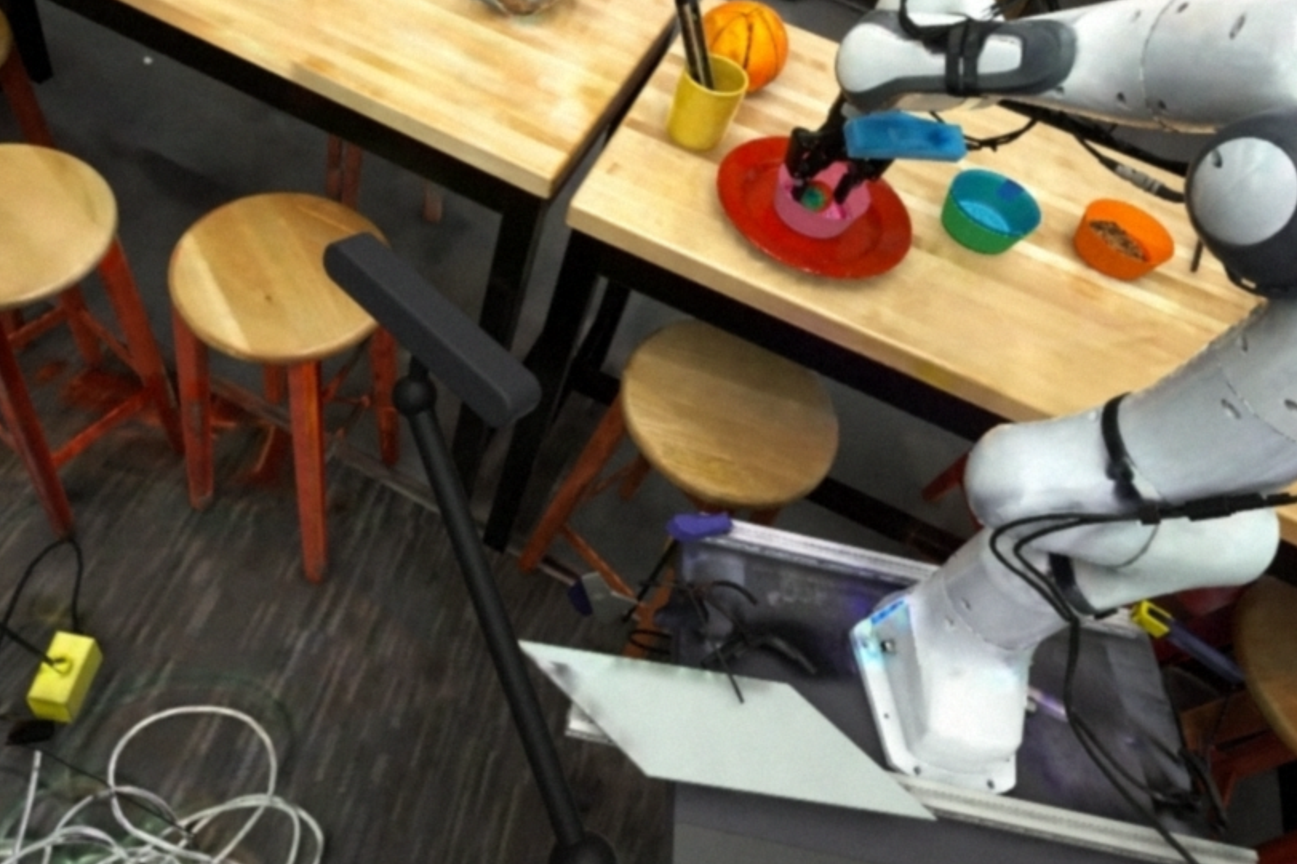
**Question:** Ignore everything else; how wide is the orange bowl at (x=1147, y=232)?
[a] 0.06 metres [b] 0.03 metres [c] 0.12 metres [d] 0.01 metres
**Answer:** [c] 0.12 metres

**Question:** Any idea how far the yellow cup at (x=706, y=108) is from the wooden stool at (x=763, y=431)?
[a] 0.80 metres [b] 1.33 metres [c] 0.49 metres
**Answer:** [c] 0.49 metres

